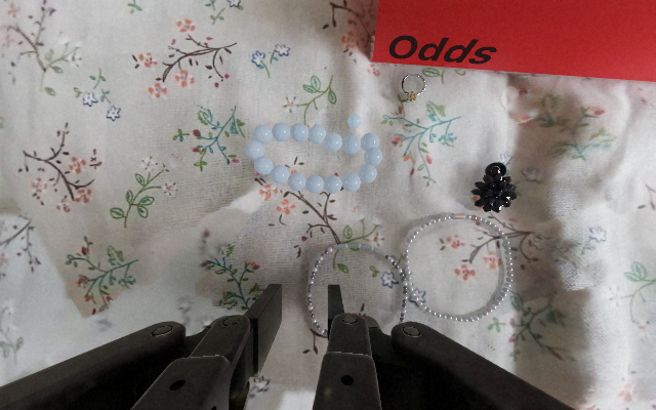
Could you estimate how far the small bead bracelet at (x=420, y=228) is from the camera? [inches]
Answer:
In camera coordinates, the small bead bracelet at (x=420, y=228) has a depth of 4.8 inches.
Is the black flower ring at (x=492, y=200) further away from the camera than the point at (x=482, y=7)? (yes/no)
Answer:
yes
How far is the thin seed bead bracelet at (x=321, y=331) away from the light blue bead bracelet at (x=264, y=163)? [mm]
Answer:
The real-world distance between the thin seed bead bracelet at (x=321, y=331) and the light blue bead bracelet at (x=264, y=163) is approximately 104 millimeters.
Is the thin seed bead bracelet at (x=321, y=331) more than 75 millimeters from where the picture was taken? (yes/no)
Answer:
yes
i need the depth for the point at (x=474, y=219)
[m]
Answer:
From where the picture was taken, the point at (x=474, y=219) is about 0.122 meters away.
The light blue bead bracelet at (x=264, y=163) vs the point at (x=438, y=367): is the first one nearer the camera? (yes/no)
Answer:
no
